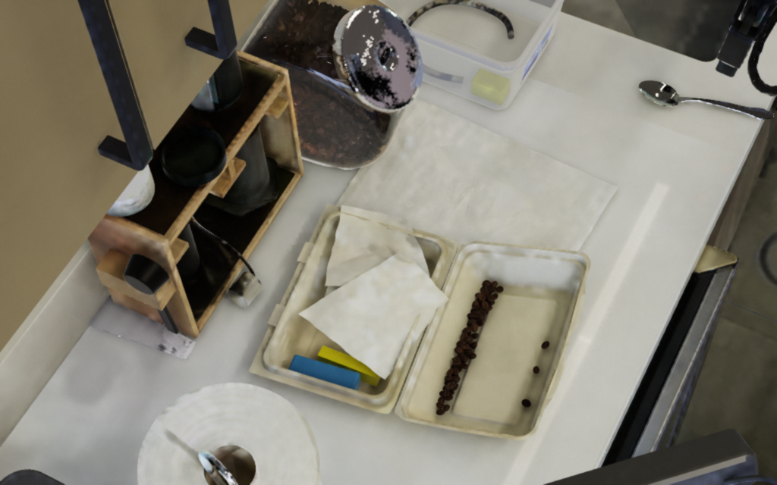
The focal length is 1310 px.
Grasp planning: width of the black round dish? approximately 0.2ft
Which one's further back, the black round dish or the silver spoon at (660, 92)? the silver spoon
